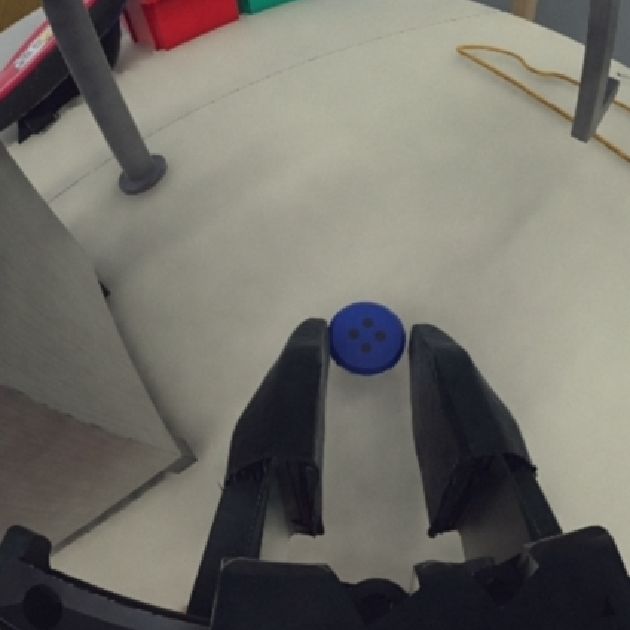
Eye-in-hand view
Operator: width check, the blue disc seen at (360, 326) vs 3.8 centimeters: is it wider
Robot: Nope.
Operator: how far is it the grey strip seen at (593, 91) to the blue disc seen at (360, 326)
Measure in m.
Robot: That's roughly 0.086 meters.
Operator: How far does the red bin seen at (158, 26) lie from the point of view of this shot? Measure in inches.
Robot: It's 12.2 inches away.
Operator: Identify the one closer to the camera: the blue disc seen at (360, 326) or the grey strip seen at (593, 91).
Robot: That's the grey strip.
